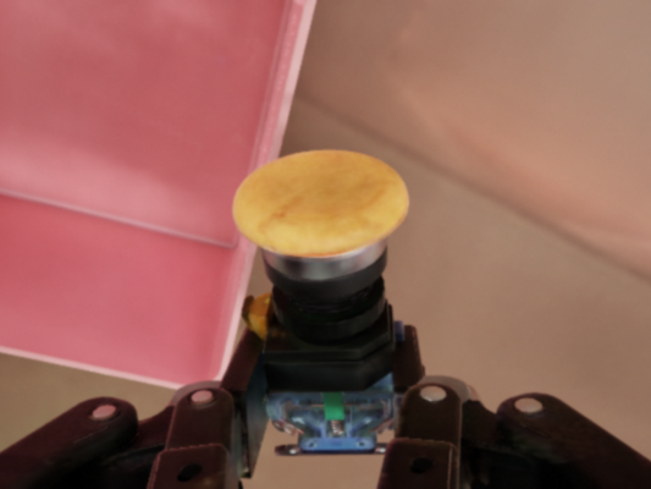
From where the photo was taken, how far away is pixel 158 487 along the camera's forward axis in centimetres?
8.8

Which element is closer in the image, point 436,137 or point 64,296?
point 64,296

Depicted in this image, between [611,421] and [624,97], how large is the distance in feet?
0.752

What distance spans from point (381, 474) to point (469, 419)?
0.117 feet

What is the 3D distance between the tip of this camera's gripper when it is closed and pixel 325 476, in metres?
0.300

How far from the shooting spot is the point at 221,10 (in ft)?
0.868

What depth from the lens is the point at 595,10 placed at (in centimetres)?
26.1

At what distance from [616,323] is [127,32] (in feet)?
1.035

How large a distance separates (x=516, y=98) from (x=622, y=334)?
0.172m

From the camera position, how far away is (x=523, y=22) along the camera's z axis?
0.869ft

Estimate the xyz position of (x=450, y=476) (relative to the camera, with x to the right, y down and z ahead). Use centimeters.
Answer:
(1.9, 3.5, 8.7)

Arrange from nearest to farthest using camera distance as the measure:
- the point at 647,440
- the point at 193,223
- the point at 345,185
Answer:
the point at 345,185 → the point at 193,223 → the point at 647,440

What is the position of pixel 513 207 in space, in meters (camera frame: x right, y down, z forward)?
(0.102, -0.020, 0.313)

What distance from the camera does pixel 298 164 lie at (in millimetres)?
131

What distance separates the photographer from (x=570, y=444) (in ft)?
0.327

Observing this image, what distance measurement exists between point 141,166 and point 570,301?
0.839 feet

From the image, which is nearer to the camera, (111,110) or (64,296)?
(64,296)

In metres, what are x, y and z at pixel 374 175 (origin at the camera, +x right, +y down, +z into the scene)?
(0.011, -0.015, 0.125)

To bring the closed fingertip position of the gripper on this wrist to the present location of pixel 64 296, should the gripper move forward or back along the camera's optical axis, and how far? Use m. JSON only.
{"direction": "forward", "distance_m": 0.104}

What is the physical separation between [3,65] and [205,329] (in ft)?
0.516

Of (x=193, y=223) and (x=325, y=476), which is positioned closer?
(x=193, y=223)

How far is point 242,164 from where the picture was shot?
30.2 centimetres

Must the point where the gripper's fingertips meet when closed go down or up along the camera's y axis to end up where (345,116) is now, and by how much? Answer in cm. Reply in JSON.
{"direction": "up", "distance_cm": 9.7}

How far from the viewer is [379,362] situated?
142mm

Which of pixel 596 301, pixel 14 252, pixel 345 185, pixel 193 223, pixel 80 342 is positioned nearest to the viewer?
pixel 345 185

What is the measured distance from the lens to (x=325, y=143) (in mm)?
299

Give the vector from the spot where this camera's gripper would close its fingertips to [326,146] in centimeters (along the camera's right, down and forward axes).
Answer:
(-0.3, -8.4, 13.4)
